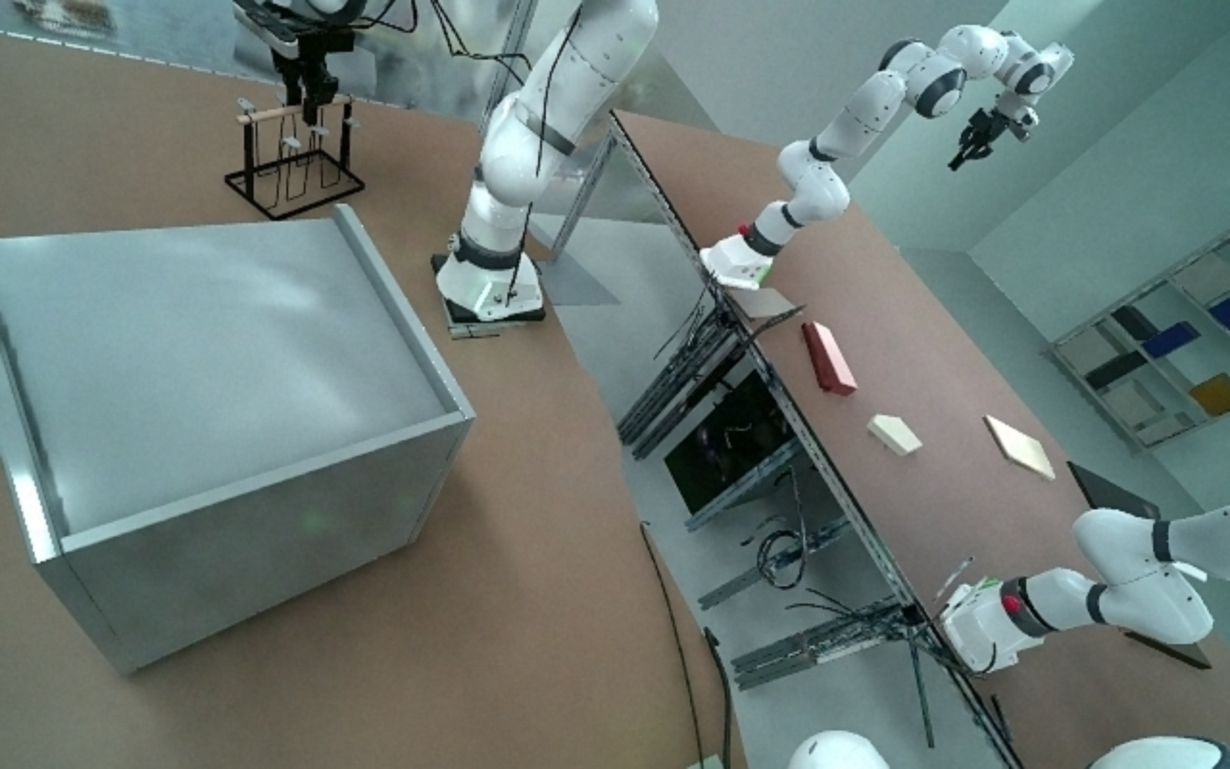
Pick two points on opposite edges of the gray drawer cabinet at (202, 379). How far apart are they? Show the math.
Actual span: about 44.8 cm
Endpoints: (134, 230), (301, 593)
Apparent span = sqrt((301 - 134)^2 + (593 - 230)^2) = 400 px
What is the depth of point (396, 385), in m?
0.625
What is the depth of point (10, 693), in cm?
59.1
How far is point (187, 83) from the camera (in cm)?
120.6
